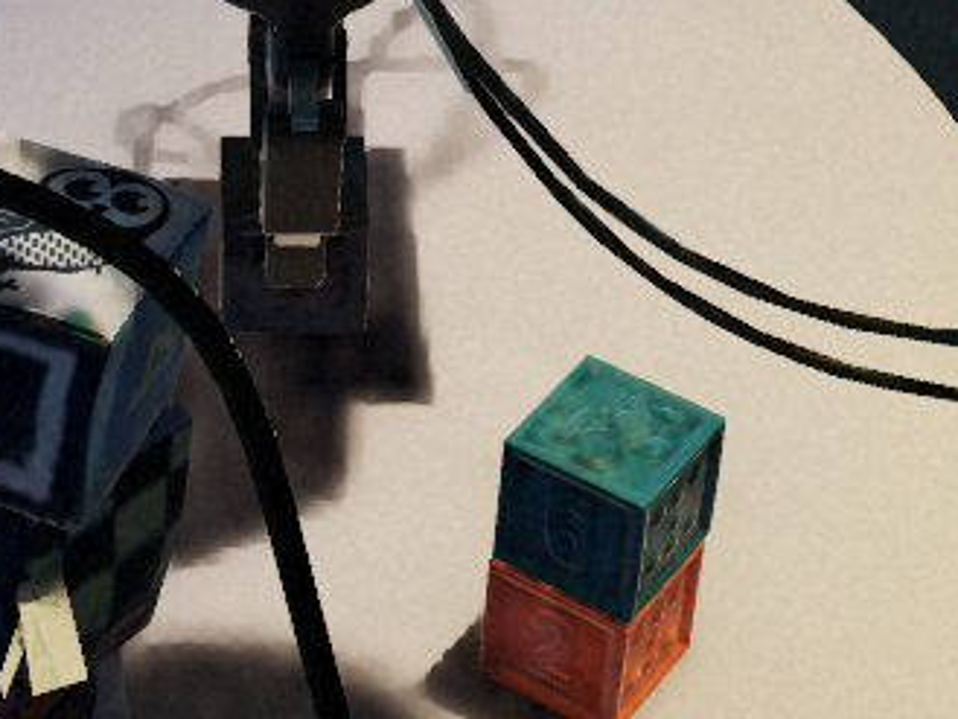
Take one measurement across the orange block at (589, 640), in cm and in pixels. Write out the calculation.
Physical size ≈ 7.5 cm
Edge pixels: (481, 640), (690, 640)
Size in pixels = 690 − 481 = 209 px
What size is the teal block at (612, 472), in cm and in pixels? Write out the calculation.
Physical size ≈ 7.6 cm
Edge pixels: (557, 590), (655, 384)
Size in pixels = √((655 − 557)² + (590 − 384)²) = 228 px
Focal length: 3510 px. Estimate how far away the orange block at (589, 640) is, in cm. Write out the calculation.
Distance from the camera = focal length × physical size / size in pixels = 3510 × 7.5 / 209 = 126.0 cm
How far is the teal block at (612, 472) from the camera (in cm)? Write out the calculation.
Distance from the camera = focal length × physical size / size in pixels = 3510 × 7.6 / 228 = 117.0 cm
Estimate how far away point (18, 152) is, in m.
1.063
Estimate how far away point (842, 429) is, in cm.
131.3
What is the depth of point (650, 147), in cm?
144.4
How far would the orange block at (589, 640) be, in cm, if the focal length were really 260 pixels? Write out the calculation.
Distance from the camera = focal length × physical size / size in pixels = 260 × 7.5 / 209 = 9.3 cm
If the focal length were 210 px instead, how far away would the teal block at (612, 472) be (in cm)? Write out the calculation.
Distance from the camera = focal length × physical size / size in pixels = 210 × 7.6 / 228 = 7.0 cm
